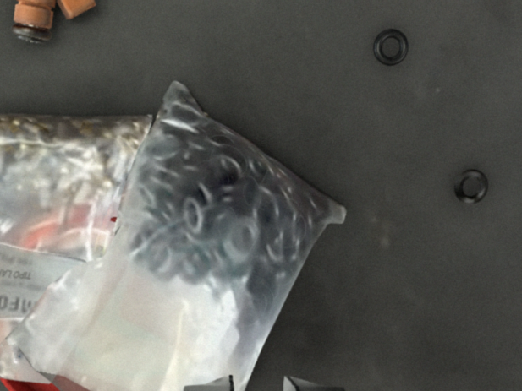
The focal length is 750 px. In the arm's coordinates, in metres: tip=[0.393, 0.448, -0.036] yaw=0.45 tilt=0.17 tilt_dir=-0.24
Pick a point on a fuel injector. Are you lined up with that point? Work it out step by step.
Fuel injector: pixel (29, 23)
Going straight down, the gripper lands at: (236, 337)
Error right in the image: about -0.073 m
Error up in the image: about 0.112 m
Image right, in the arm's axes = (cos(yaw), sin(yaw)) = (cos(0.45), sin(0.45)) = (0.900, 0.435)
Image up, in the arm's axes = (-sin(yaw), cos(yaw)) = (-0.435, 0.900)
Move = error right * image right + error up * image up = -0.073 * (0.900, 0.435) + 0.112 * (-0.435, 0.900) = (-0.114, 0.069) m
Goal = tip + move = (0.393, 0.448) + (-0.114, 0.069) = (0.279, 0.517) m
Length of the move = sqrt((-0.114)^2 + 0.069^2) = 0.133 m
Lined up (within 0.02 m)? 0.133 >= 0.02, so no
